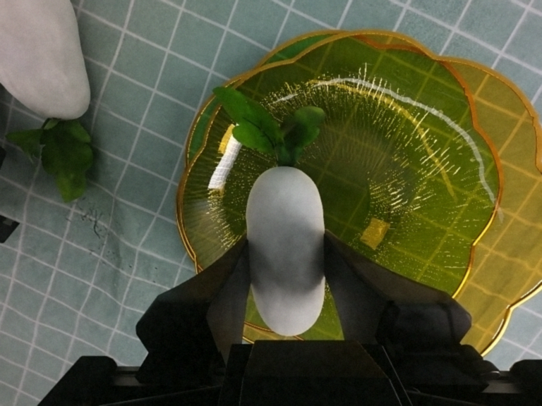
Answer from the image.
- Does the green plate near (192, 143) sit beyond the 23 cm mark from the camera? Reply YES or NO.
- NO
- What's the distance to point (308, 188) from the camera position?
- Depth: 9.4 cm.
- So how far away from us is point (25, 10) in this picture?
- About 11.6 cm from the camera.
- Is the white radish near (298, 225) at a shallower depth than point (233, 113)? Reply YES or NO.
- YES
- What's the difference between how far point (140, 10) is and how far point (57, 46) is from the camera?
- Point (140, 10) is 2.4 cm farther back.
